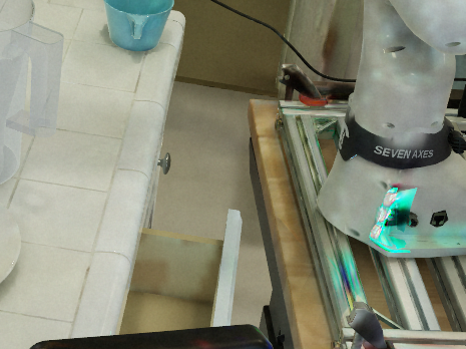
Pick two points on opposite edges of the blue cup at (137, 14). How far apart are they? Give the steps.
True span ≈ 9.0 cm
Endpoints: (103, 1), (165, 25)
Span in the image = √((165 − 103)² + (25 − 1)²) = 66 px
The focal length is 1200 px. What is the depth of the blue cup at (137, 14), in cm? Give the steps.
Depth = focal length × true span / span in the image = 1200 × 9.0 / 66 = 163.6 cm
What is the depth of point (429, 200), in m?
1.44
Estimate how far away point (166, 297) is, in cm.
150.8
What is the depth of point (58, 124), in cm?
146.5
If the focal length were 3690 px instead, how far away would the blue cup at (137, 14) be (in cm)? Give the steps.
Depth = focal length × true span / span in the image = 3690 × 9.0 / 66 = 503.2 cm
